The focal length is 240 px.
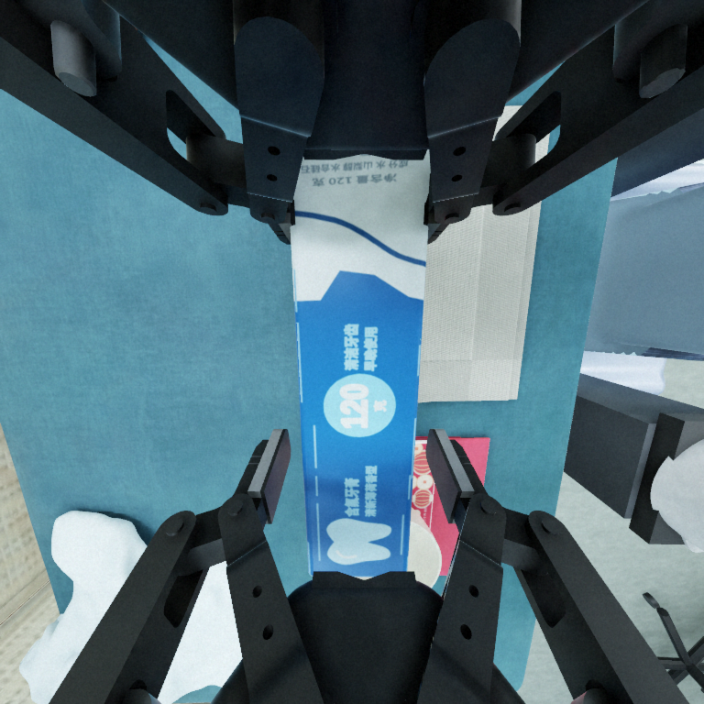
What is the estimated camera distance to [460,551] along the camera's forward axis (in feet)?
0.24

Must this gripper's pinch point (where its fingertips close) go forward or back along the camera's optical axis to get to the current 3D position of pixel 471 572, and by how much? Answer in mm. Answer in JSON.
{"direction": "back", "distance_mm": 69}

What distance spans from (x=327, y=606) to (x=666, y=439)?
1.482ft

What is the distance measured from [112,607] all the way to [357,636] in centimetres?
6.6

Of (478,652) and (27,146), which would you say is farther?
(27,146)

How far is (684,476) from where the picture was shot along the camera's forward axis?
0.28m

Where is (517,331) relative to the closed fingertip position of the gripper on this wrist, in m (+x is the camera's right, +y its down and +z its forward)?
(0.185, -0.072, 0.137)

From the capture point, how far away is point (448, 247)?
25.3 cm

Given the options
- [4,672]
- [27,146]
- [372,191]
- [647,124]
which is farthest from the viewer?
[4,672]

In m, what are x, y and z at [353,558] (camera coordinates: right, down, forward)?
(0.001, 0.112, 0.129)

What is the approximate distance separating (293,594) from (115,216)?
364mm

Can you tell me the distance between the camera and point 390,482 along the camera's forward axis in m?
0.12

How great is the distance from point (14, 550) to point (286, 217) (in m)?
0.95

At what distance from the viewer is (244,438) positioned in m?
0.30

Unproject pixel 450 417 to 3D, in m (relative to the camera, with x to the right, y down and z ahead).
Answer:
(0.122, 0.081, 0.296)

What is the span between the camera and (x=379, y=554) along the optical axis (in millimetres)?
129

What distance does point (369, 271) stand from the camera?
3.90 inches

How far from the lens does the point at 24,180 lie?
245 millimetres

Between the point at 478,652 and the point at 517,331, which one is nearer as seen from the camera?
the point at 478,652

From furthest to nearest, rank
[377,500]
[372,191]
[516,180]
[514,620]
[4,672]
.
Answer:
[4,672] → [514,620] → [377,500] → [372,191] → [516,180]

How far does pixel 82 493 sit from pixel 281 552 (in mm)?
272

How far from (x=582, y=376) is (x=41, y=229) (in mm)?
880

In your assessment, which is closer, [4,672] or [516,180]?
[516,180]

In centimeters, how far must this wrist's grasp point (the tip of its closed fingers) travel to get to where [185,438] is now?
27.4

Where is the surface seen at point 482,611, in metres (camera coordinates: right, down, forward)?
(0.033, 0.066, 0.060)

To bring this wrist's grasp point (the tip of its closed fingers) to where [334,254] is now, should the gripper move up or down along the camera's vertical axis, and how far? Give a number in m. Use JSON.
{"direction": "up", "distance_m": 0.088}

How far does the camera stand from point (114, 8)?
1.33 inches
